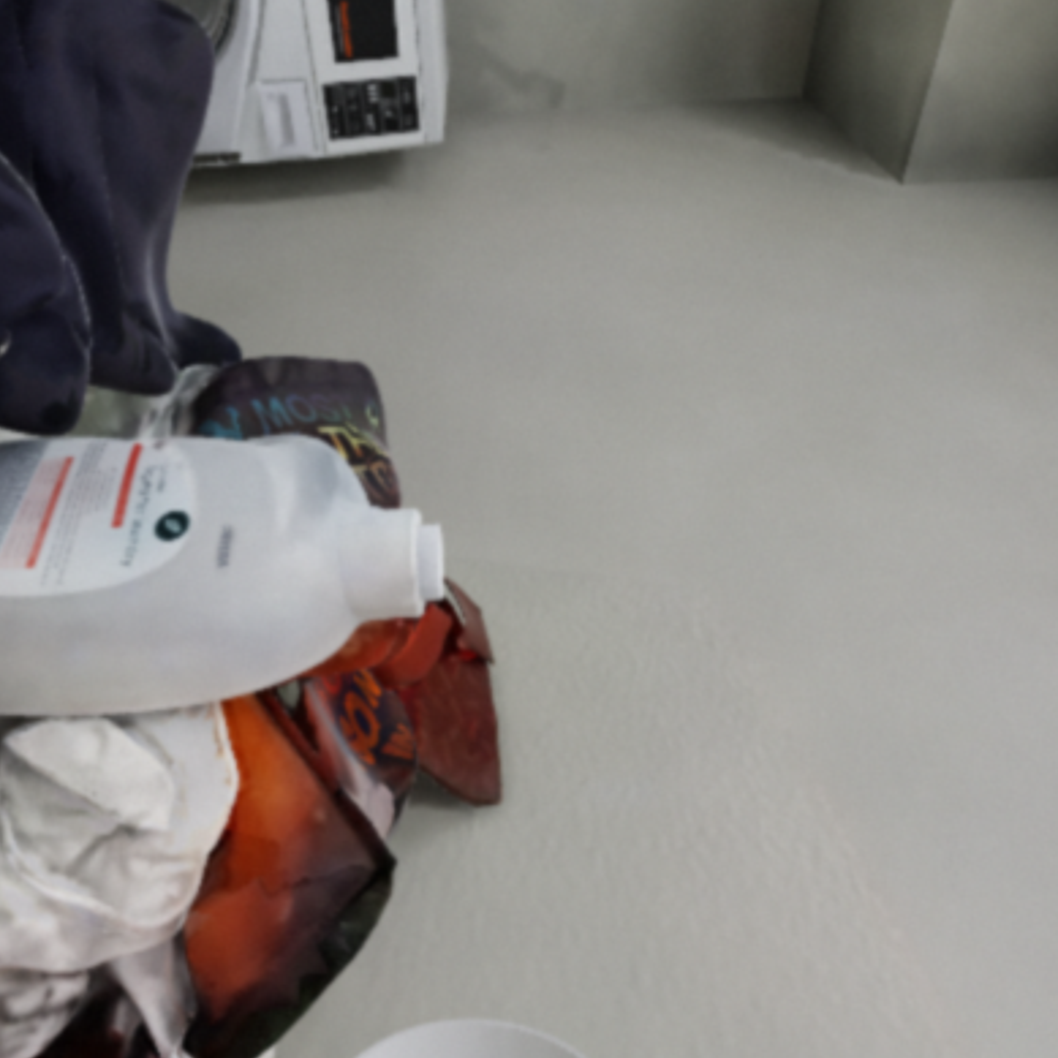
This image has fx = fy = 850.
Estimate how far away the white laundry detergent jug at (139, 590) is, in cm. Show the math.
Actual size ~ 13.9 cm
Opposite edges: (138, 440), (141, 711)
Apparent size = sqrt((141 - 138)**2 + (711 - 440)**2) = 271 px
Depth = focal length * actual size / apparent size = 850 * 13.9 / 271 = 43.6 cm
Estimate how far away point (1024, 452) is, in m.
1.100
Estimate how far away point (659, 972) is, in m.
0.639
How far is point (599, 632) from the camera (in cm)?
89.9
